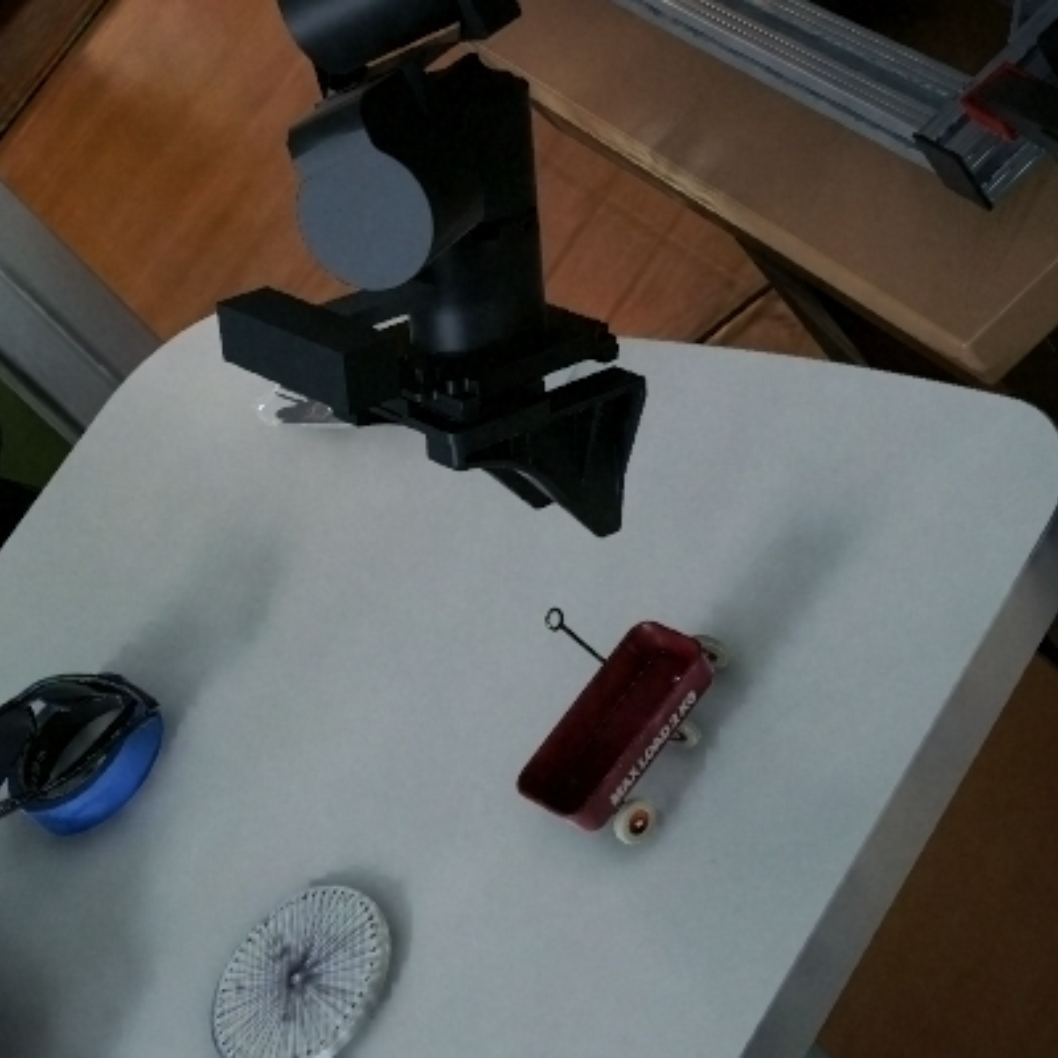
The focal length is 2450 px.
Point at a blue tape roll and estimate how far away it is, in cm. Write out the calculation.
Location: (117, 773)
Opposite edges: (44, 827), (160, 743)
Apparent span = sqrt((160 - 44)^2 + (827 - 743)^2) = 143 px
Actual span: about 8.0 cm
Distance = focal length * actual span / apparent span = 2450 * 8.0 / 143 = 137.1 cm
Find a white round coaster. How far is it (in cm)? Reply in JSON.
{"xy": [329, 966], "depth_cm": 115.8}
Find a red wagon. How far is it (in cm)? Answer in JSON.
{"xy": [625, 715], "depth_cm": 111.6}
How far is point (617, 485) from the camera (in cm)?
105.4
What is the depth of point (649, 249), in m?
2.693
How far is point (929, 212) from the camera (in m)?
1.218
